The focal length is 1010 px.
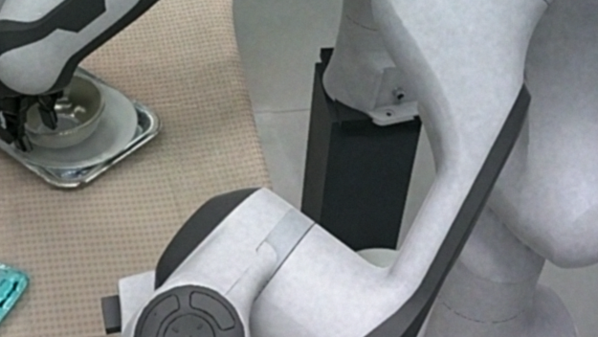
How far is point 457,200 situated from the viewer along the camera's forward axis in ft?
2.157

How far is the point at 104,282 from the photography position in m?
1.248

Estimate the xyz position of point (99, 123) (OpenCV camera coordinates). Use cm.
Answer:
(-28.8, -6.4, 144.6)

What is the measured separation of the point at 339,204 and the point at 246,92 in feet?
0.805

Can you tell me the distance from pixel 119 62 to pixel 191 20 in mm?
156

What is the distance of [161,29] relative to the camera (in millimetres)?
1619

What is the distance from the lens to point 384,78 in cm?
144.9

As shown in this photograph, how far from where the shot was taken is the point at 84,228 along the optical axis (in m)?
1.309

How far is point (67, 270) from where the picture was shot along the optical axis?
125.8cm

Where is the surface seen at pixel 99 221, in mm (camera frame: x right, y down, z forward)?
(-263, 70, 1319)

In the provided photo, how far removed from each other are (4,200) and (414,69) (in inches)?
32.97

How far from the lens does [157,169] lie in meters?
1.394

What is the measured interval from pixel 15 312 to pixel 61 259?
9.5 cm

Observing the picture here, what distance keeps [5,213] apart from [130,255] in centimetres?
18.3

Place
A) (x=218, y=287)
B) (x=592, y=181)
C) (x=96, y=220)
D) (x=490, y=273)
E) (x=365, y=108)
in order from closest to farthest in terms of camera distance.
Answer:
(x=218, y=287)
(x=592, y=181)
(x=490, y=273)
(x=96, y=220)
(x=365, y=108)

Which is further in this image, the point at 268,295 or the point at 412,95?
the point at 412,95

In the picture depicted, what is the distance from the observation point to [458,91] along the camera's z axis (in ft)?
2.096

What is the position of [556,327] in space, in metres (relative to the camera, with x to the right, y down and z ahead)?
(0.288, 0.178, 1.131)

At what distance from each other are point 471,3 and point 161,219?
78.2cm

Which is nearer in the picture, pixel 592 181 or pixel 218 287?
pixel 218 287

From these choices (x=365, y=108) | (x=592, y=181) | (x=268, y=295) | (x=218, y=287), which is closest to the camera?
(x=218, y=287)

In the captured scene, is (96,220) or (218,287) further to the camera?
(96,220)

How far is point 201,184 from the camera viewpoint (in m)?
1.380
